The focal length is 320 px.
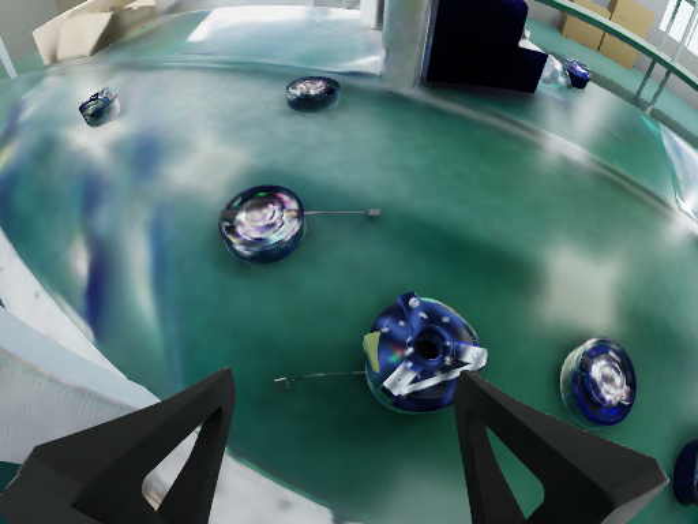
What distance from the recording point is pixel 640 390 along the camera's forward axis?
0.169 metres

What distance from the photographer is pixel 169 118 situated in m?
0.347

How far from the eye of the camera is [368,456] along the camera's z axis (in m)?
0.160

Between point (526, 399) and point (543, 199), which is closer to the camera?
point (526, 399)

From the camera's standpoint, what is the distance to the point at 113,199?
0.877ft

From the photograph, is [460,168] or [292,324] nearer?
[292,324]

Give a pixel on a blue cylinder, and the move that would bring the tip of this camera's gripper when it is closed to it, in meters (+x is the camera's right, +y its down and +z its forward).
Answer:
(428, 367), offset (0.040, 0.007, 0.038)

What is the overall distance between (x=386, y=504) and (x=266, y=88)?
0.455 metres

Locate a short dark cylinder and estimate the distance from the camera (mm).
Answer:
(300, 100), 326 mm

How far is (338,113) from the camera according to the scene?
1.112 ft

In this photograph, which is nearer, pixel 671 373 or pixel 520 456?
pixel 520 456

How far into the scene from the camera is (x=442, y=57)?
357 millimetres

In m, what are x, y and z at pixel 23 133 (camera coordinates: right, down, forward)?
(-0.687, -0.272, 0.393)

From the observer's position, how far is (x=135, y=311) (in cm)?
20.4

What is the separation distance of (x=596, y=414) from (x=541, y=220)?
17.6 centimetres

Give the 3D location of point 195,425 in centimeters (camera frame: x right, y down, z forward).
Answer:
(-4.3, 4.6, 7.6)

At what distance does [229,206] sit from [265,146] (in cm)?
10.0

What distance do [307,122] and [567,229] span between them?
289mm

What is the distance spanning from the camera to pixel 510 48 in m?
0.340
